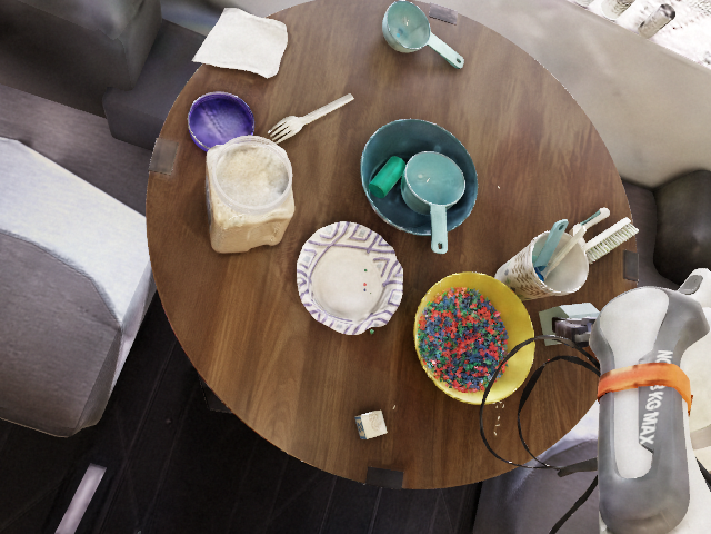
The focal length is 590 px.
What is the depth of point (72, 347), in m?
1.360
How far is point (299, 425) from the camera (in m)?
0.769
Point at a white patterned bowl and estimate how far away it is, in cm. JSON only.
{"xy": [362, 273], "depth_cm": 84.5}
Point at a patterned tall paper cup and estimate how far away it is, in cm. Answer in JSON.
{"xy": [519, 272], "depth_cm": 81.4}
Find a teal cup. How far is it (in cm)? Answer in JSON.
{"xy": [441, 177], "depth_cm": 89.4}
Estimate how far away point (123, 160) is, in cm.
150.9
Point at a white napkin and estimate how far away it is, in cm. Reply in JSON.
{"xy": [250, 51], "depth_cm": 88.1}
